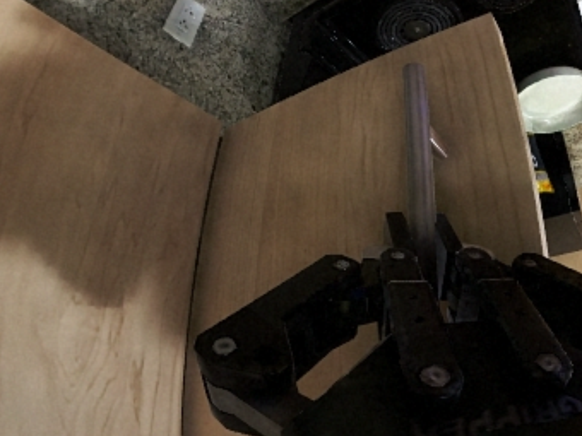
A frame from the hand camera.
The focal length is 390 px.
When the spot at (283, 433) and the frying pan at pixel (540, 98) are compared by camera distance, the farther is the frying pan at pixel (540, 98).
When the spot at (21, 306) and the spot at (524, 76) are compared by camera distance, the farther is the spot at (524, 76).
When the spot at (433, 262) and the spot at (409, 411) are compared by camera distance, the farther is the spot at (433, 262).
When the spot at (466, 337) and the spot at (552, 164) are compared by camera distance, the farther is the spot at (552, 164).
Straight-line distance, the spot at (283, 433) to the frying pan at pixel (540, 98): forty-six inches.
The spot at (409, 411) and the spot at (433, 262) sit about three inches from each other.
